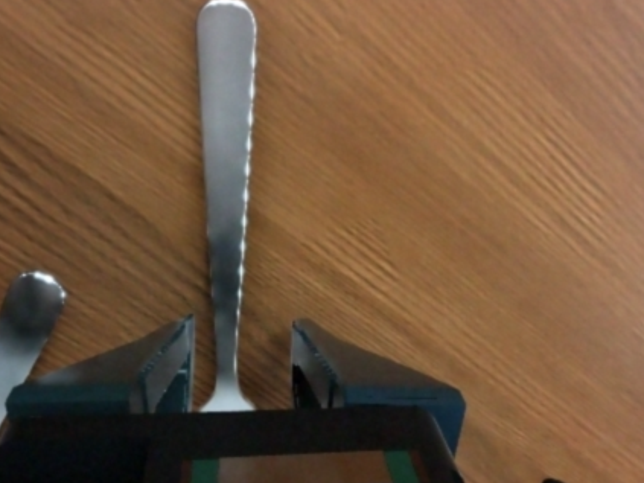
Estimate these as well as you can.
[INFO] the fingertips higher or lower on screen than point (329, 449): higher
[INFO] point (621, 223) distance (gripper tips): 5.0 in
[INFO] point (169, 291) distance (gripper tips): 1.2 in
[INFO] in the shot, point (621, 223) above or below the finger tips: above
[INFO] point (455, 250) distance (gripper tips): 2.9 in
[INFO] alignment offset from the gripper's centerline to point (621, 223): right 4.8 in / up 1.1 in
